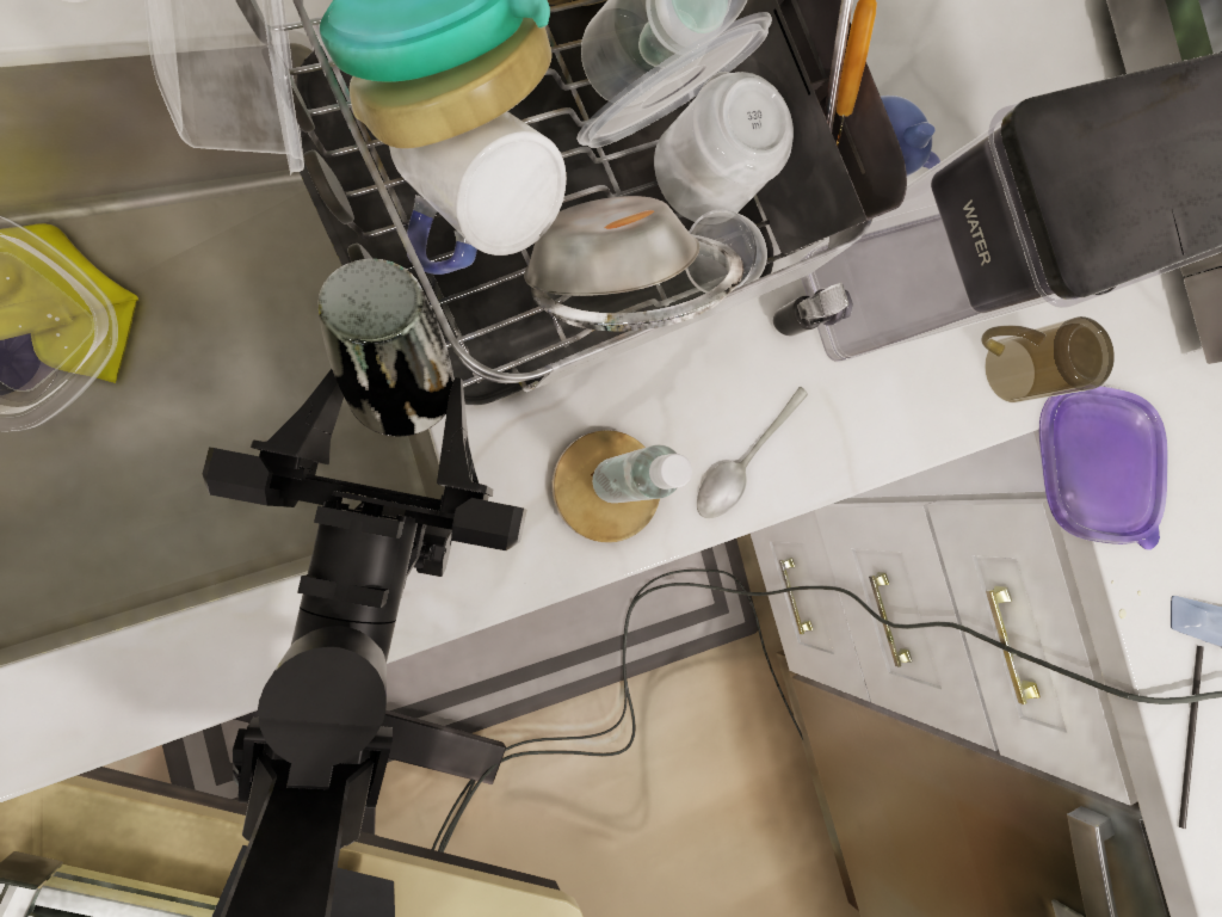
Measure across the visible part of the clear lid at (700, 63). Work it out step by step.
Actual span: about 14.9 cm
Endpoints: (581, 144), (770, 17)
Apparent span = sqrt((770 - 581)^2 + (144 - 17)^2) = 228 px
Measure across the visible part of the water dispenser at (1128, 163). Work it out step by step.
Actual span: about 12.6 cm
Endpoints: (1107, 78), (1155, 270)
Apparent span = sqrt((1155 - 1107)^2 + (270 - 78)^2) = 198 px
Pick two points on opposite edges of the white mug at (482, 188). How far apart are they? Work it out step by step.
Actual span: about 7.7 cm
Endpoints: (466, 132), (502, 255)
Apparent span = sqrt((502 - 466)^2 + (255 - 132)^2) = 128 px
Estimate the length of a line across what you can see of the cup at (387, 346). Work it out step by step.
Actual span: about 6.3 cm
Endpoints: (330, 365), (440, 329)
Apparent span = sqrt((440 - 330)^2 + (365 - 329)^2) = 116 px
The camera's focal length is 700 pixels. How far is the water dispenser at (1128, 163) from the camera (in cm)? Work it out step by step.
Depth = focal length * actual span / apparent span = 700 * 12.6 / 198 = 44.5 cm
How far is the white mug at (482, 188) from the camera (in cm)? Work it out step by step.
Depth = focal length * actual span / apparent span = 700 * 7.7 / 128 = 42.1 cm
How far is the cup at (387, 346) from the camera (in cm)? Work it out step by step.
Depth = focal length * actual span / apparent span = 700 * 6.3 / 116 = 38.0 cm
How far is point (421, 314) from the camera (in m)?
0.367
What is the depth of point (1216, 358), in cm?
79.0
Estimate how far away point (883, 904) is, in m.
1.447
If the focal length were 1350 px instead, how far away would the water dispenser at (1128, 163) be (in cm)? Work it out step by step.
Depth = focal length * actual span / apparent span = 1350 * 12.6 / 198 = 85.9 cm
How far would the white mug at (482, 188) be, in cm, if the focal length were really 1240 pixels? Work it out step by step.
Depth = focal length * actual span / apparent span = 1240 * 7.7 / 128 = 74.6 cm
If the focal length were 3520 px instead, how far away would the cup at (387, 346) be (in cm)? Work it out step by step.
Depth = focal length * actual span / apparent span = 3520 * 6.3 / 116 = 191.2 cm
